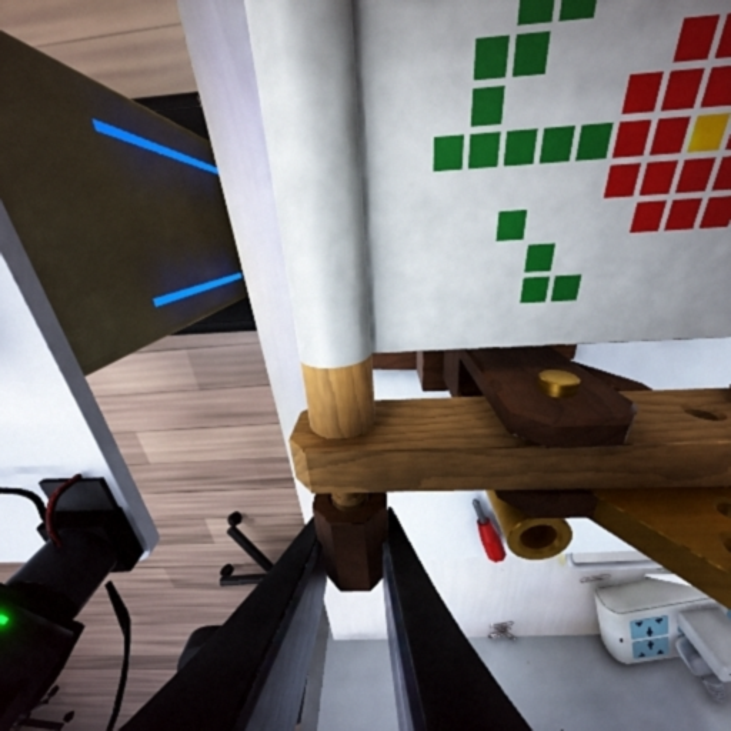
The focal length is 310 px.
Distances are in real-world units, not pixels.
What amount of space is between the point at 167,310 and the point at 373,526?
1.861ft

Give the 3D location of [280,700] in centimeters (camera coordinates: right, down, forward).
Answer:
(-1.7, 6.6, 6.1)

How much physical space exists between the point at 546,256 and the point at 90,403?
0.354 meters

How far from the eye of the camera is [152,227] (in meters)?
0.492

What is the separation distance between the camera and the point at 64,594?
0.253 meters

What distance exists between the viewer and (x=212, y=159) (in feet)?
2.239

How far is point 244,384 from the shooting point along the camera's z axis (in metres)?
1.111

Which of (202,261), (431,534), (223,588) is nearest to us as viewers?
(431,534)

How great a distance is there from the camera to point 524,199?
0.055 metres

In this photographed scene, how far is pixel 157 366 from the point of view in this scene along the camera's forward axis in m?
1.095

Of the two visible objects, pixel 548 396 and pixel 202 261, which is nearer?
pixel 548 396

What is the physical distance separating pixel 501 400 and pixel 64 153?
0.540 metres

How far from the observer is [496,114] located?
1.99 inches

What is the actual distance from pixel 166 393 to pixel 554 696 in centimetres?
126.0

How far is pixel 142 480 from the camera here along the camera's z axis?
1314 millimetres

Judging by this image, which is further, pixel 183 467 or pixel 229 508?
pixel 229 508

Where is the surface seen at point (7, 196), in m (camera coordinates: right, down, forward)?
(-0.348, -0.165, 0.301)
